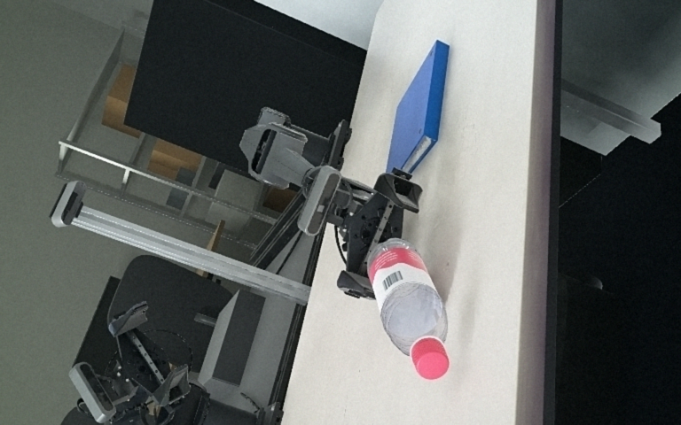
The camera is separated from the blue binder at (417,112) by 104.9 centimeters.
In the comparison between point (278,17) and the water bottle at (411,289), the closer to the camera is the water bottle at (411,289).
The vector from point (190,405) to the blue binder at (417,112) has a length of 57.4 centimeters.
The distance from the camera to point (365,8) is 181.4 centimeters.
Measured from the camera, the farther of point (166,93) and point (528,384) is point (166,93).
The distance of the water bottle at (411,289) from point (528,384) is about 17.6 centimeters.
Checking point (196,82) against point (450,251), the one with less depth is point (450,251).
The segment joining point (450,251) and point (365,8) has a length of 114.7 centimeters.
